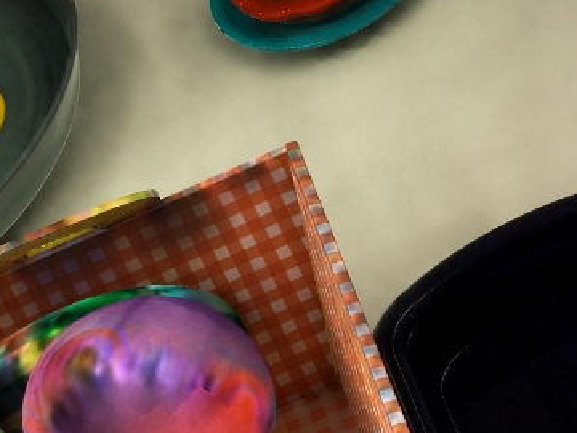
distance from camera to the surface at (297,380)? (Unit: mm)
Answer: 954
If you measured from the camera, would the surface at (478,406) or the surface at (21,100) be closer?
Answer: surface at (478,406)
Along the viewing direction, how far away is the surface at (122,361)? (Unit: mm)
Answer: 823
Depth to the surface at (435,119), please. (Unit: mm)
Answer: 1042
